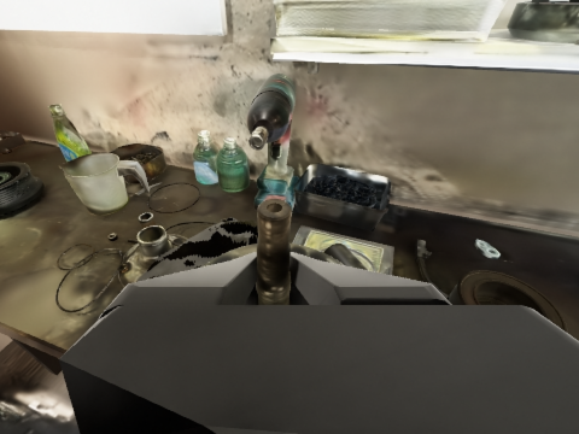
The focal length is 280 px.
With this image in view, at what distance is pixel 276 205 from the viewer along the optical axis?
0.087m

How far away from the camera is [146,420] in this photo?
1.27 inches

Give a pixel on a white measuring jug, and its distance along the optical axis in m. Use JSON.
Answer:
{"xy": [111, 195], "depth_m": 0.470}

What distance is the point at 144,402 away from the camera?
0.102 feet

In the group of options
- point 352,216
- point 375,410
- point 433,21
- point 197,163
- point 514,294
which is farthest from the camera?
point 197,163

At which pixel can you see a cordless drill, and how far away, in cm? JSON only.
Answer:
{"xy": [269, 95], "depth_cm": 35.5}

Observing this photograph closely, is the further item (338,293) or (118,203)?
(118,203)

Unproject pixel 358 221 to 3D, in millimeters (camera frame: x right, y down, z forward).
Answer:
(113, 7, 473)

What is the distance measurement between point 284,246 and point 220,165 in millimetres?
468

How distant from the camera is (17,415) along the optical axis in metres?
0.928

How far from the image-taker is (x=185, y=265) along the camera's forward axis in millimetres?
321

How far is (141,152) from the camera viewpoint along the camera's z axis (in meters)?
0.627

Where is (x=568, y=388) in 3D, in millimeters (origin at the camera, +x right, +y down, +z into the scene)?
(30, 19, 32)

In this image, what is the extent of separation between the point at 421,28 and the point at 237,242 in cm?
27.9

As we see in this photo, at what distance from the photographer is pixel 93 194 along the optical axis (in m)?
0.451

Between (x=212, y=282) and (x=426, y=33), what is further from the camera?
(x=426, y=33)

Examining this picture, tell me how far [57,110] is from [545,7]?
28.18 inches

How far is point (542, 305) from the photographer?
34.1 centimetres

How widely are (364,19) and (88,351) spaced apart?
0.325m
